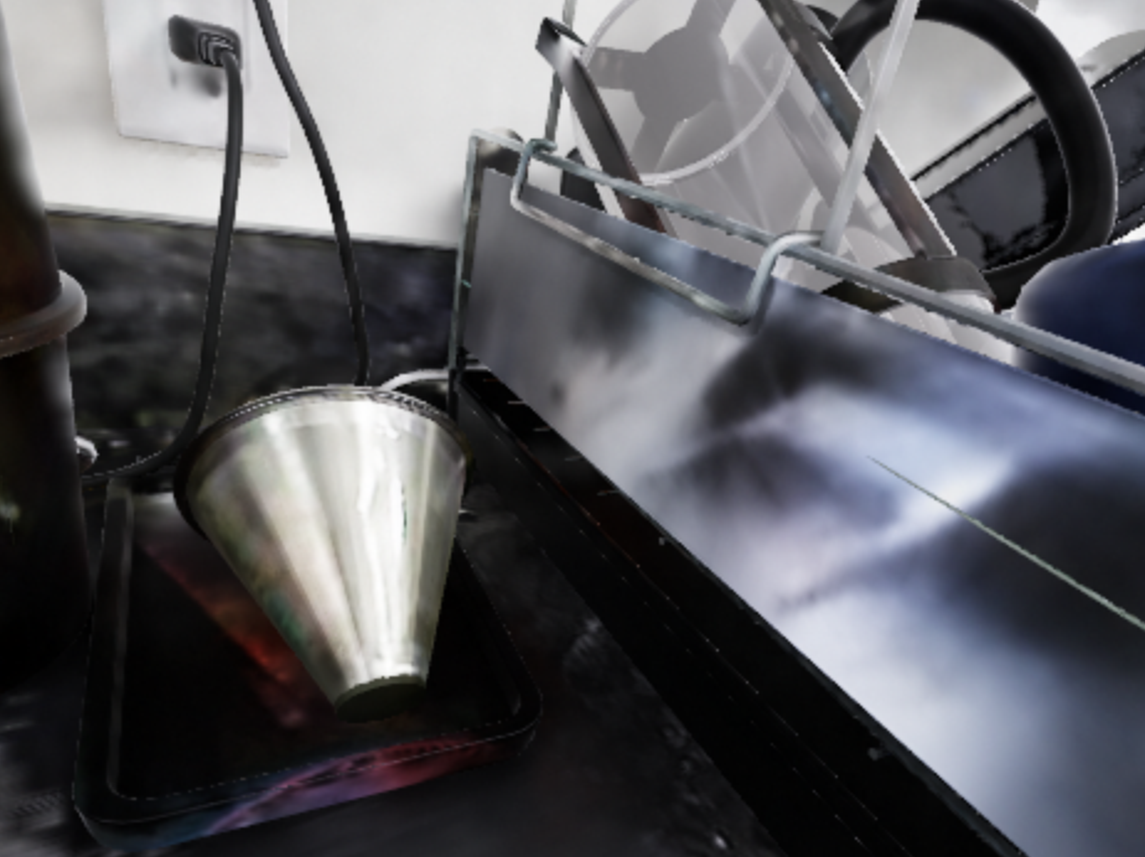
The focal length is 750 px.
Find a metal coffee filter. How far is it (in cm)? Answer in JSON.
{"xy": [348, 521], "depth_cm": 22.8}
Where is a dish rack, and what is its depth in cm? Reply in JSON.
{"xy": [898, 551], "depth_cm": 16.7}
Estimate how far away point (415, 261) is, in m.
0.417
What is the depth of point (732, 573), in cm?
21.5
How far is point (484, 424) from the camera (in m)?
0.378
